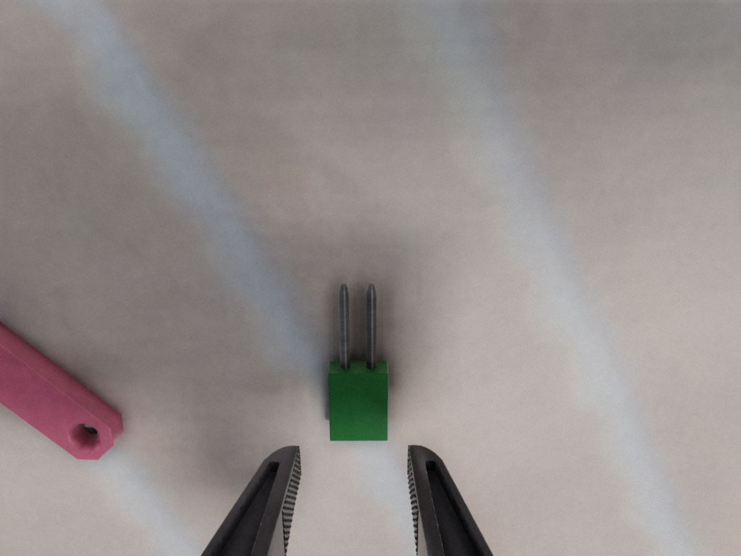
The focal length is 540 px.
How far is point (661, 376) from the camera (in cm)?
17.4
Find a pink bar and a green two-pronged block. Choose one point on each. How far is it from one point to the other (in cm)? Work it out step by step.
Pink bar: at (35, 386), depth ≈ 16.2 cm
Green two-pronged block: at (346, 383), depth ≈ 16.2 cm
Offset in the image plane ≈ 9.3 cm
Depth offset = 16.2 - 16.2 = 0.0 cm
Distance = √(offset in the image plane² + depth offset²) = √(9.3² + 0.0²) = 9.3 cm
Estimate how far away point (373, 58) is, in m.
0.139
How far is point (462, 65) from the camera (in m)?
0.141
